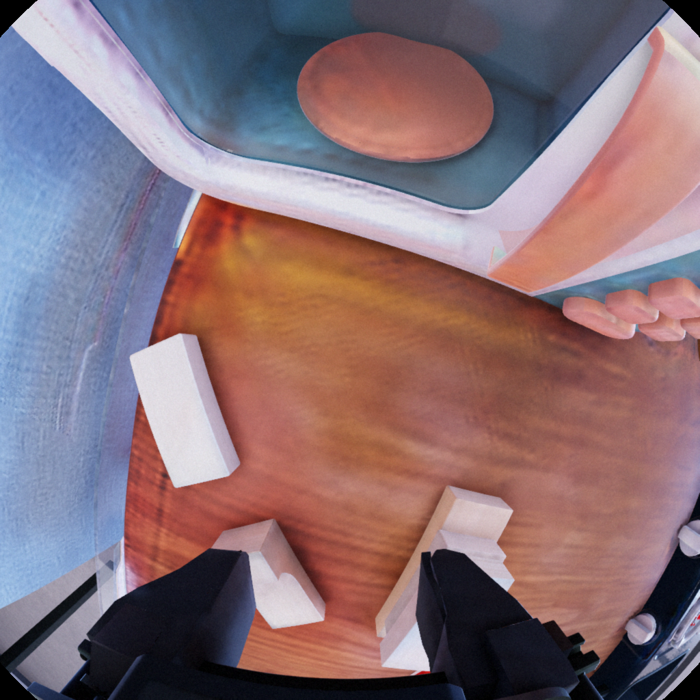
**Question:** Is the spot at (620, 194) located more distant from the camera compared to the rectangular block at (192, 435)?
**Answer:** no

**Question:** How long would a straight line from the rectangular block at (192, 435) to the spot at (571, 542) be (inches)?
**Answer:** Approximately 8.1 inches.

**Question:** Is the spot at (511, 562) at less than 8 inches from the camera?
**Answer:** yes

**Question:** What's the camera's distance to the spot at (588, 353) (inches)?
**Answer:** Approximately 5.2 inches.

